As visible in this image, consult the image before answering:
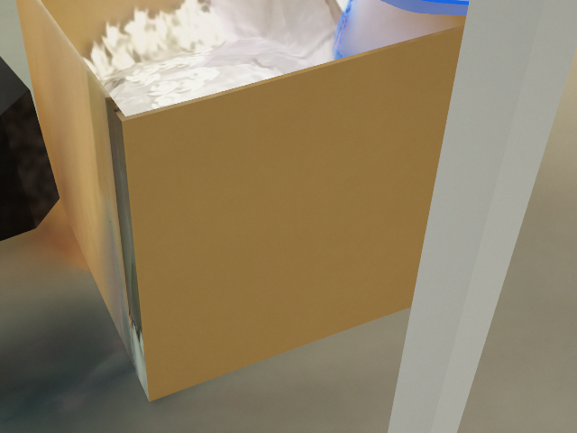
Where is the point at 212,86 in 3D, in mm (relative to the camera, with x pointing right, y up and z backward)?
(-117, 200, -918)

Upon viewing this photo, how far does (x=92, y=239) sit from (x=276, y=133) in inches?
14.96

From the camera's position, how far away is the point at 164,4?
101.5 centimetres

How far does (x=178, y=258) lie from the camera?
0.650 metres

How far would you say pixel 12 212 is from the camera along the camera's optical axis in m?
0.948

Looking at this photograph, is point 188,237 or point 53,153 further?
point 53,153

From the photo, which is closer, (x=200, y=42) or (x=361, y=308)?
(x=361, y=308)

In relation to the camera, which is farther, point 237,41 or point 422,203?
point 237,41

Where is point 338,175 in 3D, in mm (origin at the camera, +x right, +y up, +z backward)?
(55, 45, -658)

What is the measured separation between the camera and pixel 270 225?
0.665m

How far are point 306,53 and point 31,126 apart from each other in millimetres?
455

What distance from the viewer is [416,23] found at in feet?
2.442

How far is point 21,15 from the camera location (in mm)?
931

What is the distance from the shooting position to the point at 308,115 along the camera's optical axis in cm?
60.5

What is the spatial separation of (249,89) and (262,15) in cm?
56.4

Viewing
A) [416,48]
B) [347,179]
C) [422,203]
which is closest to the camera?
[416,48]

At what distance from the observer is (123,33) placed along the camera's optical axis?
1.020m

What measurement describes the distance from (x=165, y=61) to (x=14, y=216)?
362 millimetres

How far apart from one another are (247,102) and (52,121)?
0.464m

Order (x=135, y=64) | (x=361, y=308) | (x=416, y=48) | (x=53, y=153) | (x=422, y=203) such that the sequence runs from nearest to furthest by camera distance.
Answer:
(x=416, y=48) < (x=422, y=203) < (x=361, y=308) < (x=53, y=153) < (x=135, y=64)

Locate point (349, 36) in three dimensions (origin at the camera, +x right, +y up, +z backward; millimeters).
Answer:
(88, 260, -867)

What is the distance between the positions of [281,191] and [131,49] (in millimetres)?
542

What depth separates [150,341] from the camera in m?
0.702
